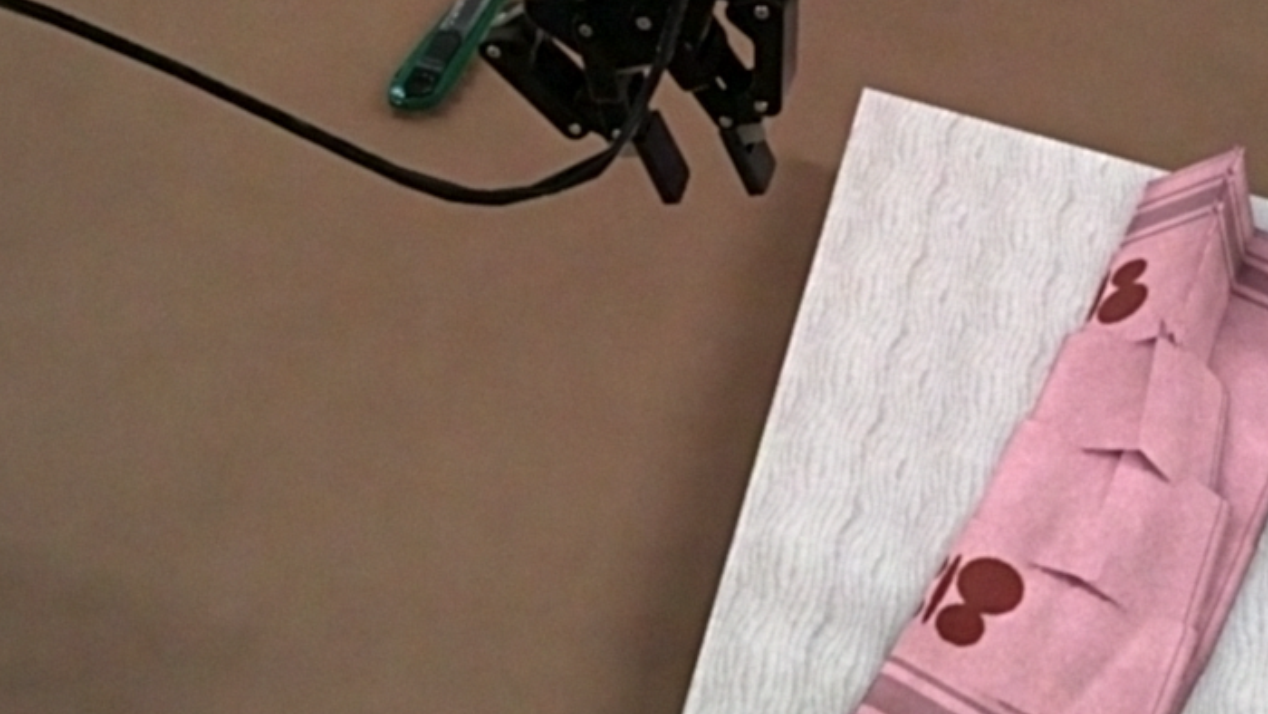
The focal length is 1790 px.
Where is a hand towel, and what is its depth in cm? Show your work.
Location: (1060, 560)
Edge pixels: (1009, 443), (1245, 576)
Size in the image = sqrt((1245 - 1009)^2 + (576 - 443)^2) = 271 px
Physical size ≈ 14.0 cm
Depth = focal length * physical size / size in the image = 1790 * 14.0 / 271 = 92.5 cm
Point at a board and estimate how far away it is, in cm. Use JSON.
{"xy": [888, 323], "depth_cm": 103.6}
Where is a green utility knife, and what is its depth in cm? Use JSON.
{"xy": [462, 26], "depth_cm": 124.3}
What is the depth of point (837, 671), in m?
0.874
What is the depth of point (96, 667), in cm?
89.6
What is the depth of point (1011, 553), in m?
0.922
